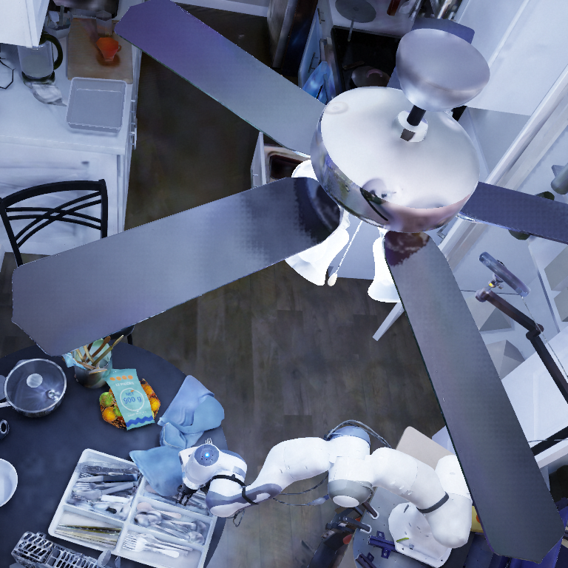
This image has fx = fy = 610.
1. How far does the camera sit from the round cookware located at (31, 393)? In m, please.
around 2.07 meters
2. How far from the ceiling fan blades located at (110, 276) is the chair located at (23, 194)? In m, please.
around 1.86 meters
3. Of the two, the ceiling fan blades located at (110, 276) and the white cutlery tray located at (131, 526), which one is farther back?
the white cutlery tray
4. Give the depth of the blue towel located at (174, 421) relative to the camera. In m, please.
around 2.23 meters
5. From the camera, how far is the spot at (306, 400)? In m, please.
around 3.20 meters
